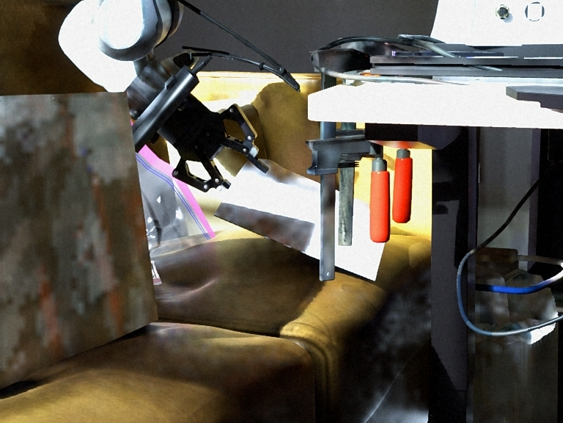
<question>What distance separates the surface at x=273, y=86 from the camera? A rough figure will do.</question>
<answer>2.0m.</answer>
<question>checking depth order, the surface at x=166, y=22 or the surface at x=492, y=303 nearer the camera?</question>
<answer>The surface at x=166, y=22.</answer>
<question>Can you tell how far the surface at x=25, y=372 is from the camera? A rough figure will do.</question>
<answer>1.1m.</answer>
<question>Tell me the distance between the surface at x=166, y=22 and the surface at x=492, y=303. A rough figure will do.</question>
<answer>0.9m.</answer>
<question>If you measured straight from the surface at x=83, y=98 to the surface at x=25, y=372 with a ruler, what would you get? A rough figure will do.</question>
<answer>0.3m.</answer>
